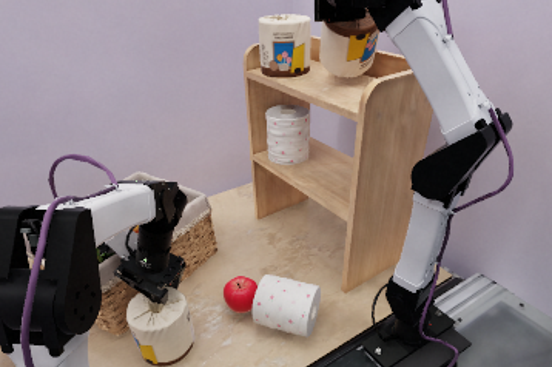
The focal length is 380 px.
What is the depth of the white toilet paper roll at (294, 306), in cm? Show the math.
Real size ≈ 14.3 cm
Edges: (254, 297), (317, 312)
Size in pixels = √((317 − 254)² + (312 − 297)²) = 65 px
Distance from the camera = focal length × real size ÷ size in pixels = 380 × 14.3 ÷ 65 = 83.6 cm
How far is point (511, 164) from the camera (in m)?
0.502
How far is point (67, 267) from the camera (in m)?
0.365
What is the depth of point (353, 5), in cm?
53.8
